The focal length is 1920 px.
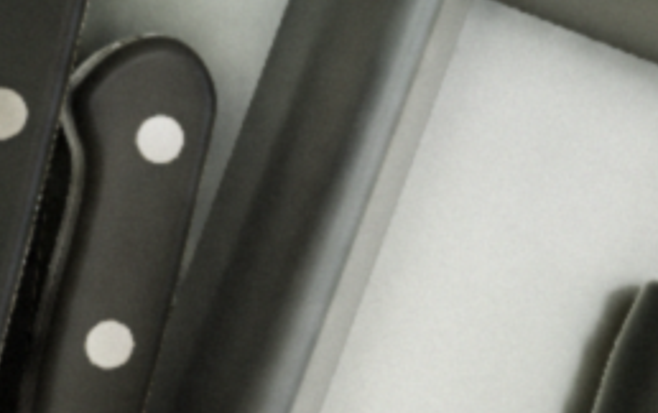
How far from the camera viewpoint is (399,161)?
12.34 inches

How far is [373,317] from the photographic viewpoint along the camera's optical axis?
1.089 ft

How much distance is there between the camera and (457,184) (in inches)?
13.08

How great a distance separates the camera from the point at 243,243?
0.313m

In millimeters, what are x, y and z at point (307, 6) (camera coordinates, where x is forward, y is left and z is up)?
(319, 4, 33)

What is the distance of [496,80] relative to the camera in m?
0.332

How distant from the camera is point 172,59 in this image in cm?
30.6

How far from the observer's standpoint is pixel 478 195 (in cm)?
33.3

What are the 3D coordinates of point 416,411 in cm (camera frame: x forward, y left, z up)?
(33.4, -1.5, -3.5)

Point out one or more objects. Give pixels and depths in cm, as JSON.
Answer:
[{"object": "bread knife", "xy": [131, 141], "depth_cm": 30.5}]

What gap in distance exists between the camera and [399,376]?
1.093 ft
